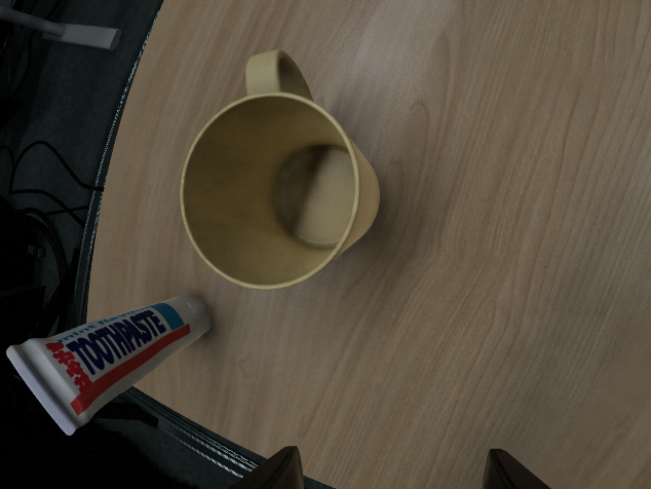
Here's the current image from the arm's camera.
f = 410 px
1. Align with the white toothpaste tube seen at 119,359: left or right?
Hmm, left.
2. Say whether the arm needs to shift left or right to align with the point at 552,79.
I'd say right.
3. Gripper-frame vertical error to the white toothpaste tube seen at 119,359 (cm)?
You'd move 2.8 centimetres down.
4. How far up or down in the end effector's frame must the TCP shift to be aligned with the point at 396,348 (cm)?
Move the gripper 5.5 centimetres down.
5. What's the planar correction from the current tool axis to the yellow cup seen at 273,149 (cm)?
Go 7.2 centimetres left and 7.7 centimetres up.
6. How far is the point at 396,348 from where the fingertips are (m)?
roughly 0.184 metres
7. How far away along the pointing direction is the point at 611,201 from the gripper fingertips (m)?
Something like 0.173 metres.
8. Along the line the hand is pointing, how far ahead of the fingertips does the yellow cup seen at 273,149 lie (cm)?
16.6 centimetres.
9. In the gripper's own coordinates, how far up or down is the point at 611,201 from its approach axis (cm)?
Move 5.1 centimetres up.
